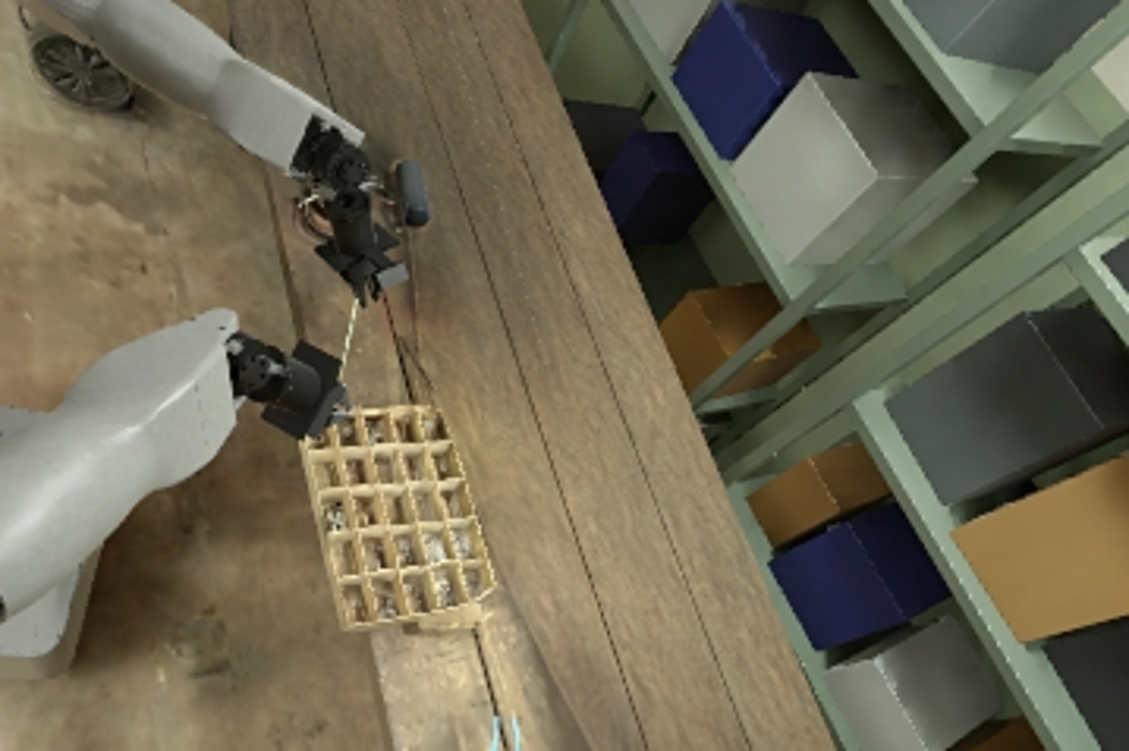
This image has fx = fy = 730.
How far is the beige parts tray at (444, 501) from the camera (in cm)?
109.0
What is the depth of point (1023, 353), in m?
1.204
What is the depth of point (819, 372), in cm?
187.6
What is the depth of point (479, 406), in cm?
121.4
